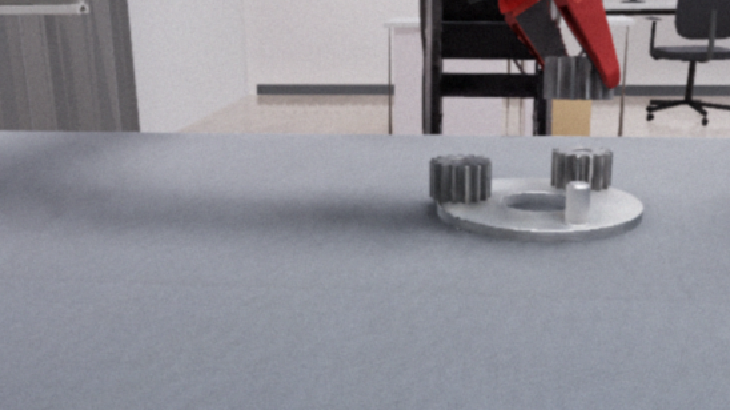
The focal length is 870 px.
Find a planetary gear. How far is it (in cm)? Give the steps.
Position in the image: (557, 75)
Endpoints: (543, 77), (599, 77)
Apparent span = 599 − 543 = 56 px
Physical span ≈ 3.4 cm
Depth = focal length × physical span ÷ apparent span = 870 × 3.4 ÷ 56 = 52.8 cm
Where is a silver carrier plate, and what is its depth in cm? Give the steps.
Position in the image: (513, 225)
Endpoints: (436, 210), (643, 210)
Apparent span = 643 − 436 = 207 px
Physical span ≈ 13.5 cm
Depth = focal length × physical span ÷ apparent span = 870 × 13.5 ÷ 207 = 56.7 cm
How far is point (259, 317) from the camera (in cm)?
42.6
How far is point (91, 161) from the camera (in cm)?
78.1
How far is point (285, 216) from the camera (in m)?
0.599
